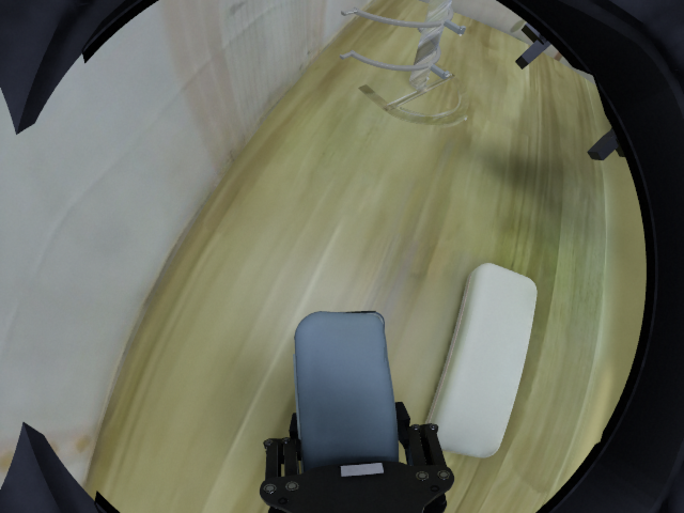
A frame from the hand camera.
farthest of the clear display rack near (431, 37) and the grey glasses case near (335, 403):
The clear display rack.
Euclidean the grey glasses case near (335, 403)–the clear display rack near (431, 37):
350 millimetres.
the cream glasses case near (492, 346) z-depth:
217 millimetres.
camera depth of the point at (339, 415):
151 millimetres.
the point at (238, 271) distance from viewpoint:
265 millimetres.
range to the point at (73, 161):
129 millimetres.
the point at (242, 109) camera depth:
281 millimetres.
